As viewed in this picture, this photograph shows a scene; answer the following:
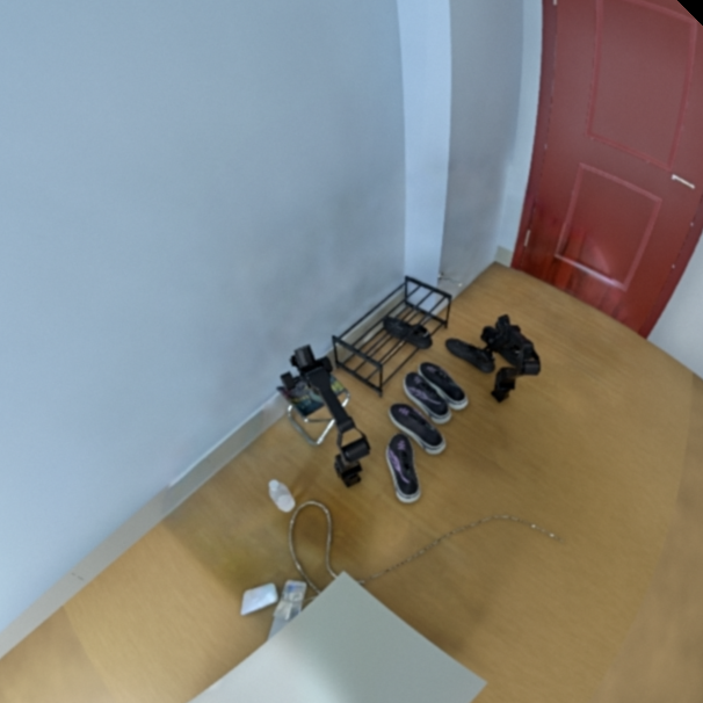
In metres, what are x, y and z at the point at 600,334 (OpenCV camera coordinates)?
(1.480, -0.125, 1.764)

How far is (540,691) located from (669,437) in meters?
1.34

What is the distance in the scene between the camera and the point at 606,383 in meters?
1.53

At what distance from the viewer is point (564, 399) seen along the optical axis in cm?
148.8

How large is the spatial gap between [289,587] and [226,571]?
25.2cm

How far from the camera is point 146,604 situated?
939 millimetres

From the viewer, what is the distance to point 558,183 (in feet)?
5.38

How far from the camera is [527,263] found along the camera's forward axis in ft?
6.93

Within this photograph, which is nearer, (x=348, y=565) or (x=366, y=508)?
(x=348, y=565)

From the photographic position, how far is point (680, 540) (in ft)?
3.06

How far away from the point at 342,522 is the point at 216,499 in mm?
516

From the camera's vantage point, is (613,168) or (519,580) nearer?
(519,580)

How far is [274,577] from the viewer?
1.05 m

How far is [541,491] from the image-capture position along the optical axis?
1205 mm

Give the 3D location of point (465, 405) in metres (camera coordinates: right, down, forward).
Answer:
(0.507, 0.232, 1.509)

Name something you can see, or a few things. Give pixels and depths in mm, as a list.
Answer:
- folding stool [303,400]: 1319 mm

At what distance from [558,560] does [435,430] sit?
28.21 inches
